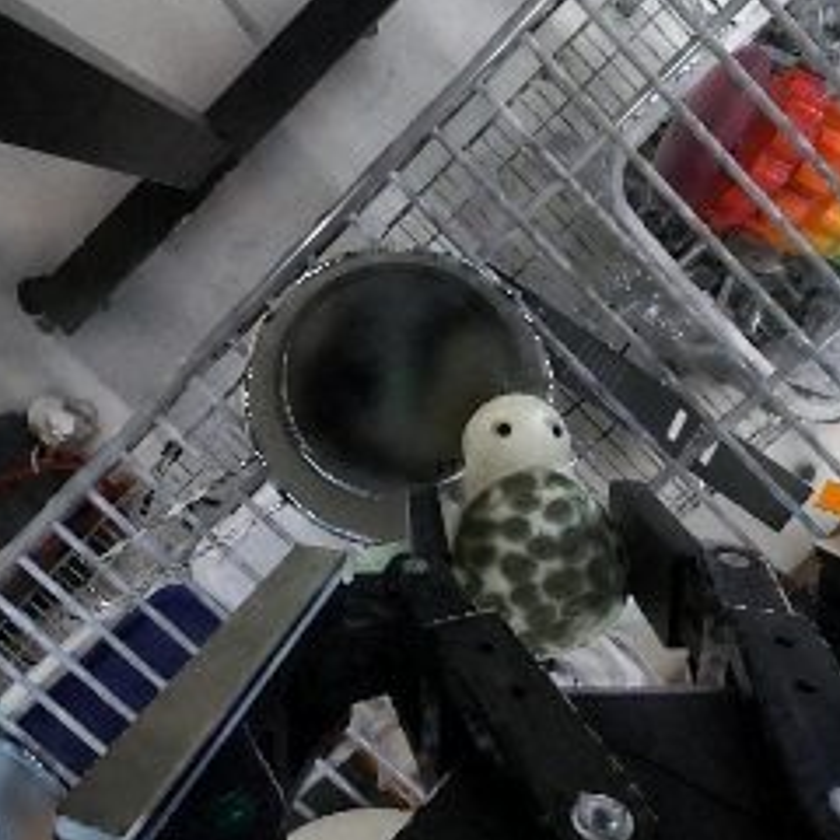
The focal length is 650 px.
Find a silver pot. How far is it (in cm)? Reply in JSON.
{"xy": [372, 390], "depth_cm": 23.0}
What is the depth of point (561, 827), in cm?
6.4
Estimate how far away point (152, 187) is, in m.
0.848
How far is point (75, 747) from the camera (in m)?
0.708
